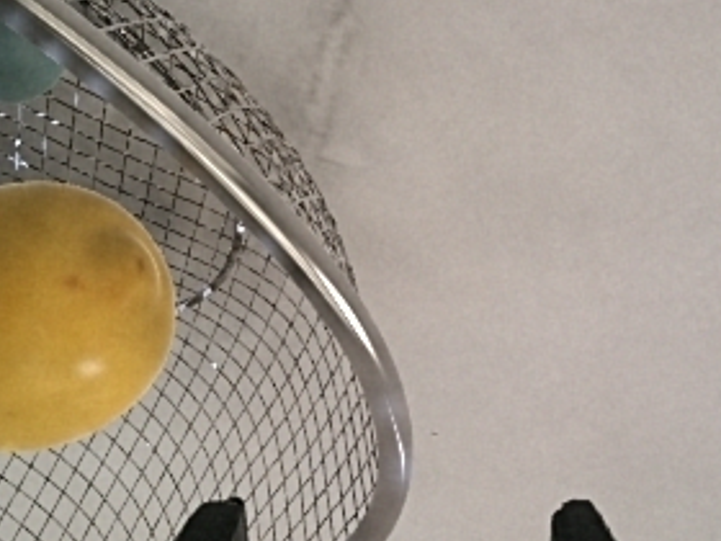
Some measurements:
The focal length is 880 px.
Operator: Of the point at (x=287, y=24) and the silver wire mesh basket located at (x=81, y=47), which has the smaller depth?
1) the silver wire mesh basket located at (x=81, y=47)
2) the point at (x=287, y=24)
Robot: 1
Operator: Looking at this photo, is the point at (x=271, y=199) or the point at (x=529, y=256) farther from where the picture was taken?
1) the point at (x=529, y=256)
2) the point at (x=271, y=199)
Robot: 1
Operator: Give the depth of the point at (x=590, y=148) relative to the camera.
1) 1.8 inches
2) 7.0 inches
3) 3.5 inches
4) 0.9 inches
Robot: 2
Operator: Check if the point at (x=266, y=186) is closer to camera than the point at (x=557, y=155).
1) Yes
2) No
Robot: 1
Operator: Measure the point at (x=287, y=24) to the silver wire mesh basket located at (x=81, y=47), straight line.
1) 3.0 inches
2) 2.1 inches
Robot: 1
Operator: What distance separates the point at (x=271, y=199) from the point at (x=557, y=155)?
1) 1.2 inches
2) 3.3 inches
3) 1.6 inches
4) 2.3 inches
Robot: 2
Operator: what is distance of the point at (x=256, y=191) to the camera
1) 7.6 inches
2) 4.6 inches
3) 12.7 inches
4) 21.1 inches
Robot: 2
